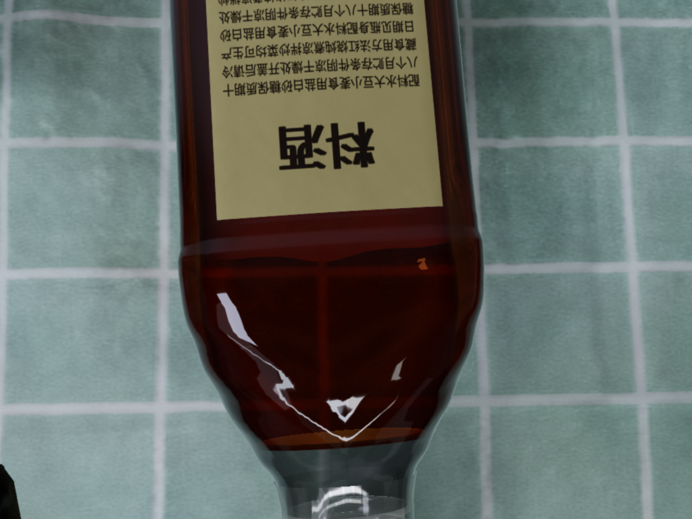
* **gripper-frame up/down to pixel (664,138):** 3 centimeters up
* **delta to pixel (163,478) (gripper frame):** 6 centimeters to the left; 6 centimeters down; 10 centimeters forward
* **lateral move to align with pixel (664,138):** 10 centimeters to the right
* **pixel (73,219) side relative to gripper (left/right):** left
